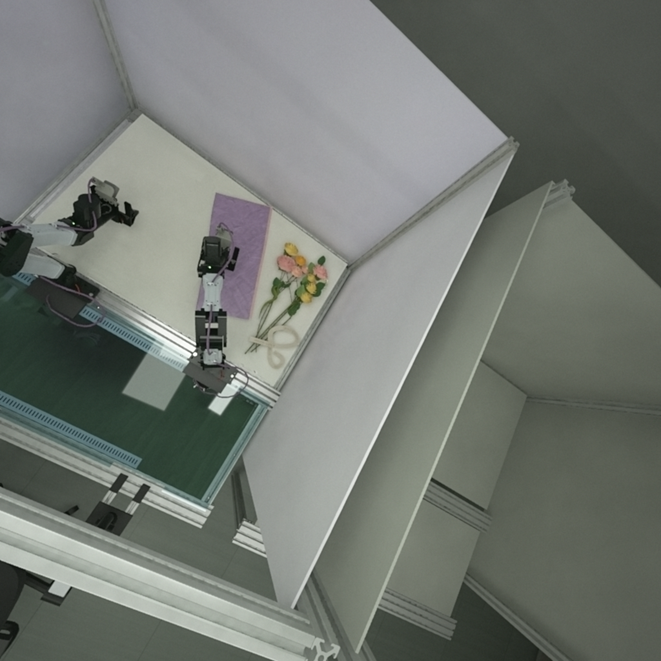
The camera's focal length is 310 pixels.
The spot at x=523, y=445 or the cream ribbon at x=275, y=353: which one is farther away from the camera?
spot at x=523, y=445
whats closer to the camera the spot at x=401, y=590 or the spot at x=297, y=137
spot at x=297, y=137
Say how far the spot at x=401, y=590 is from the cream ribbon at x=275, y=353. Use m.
1.28
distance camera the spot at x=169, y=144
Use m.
1.37
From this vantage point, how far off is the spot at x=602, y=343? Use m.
1.19
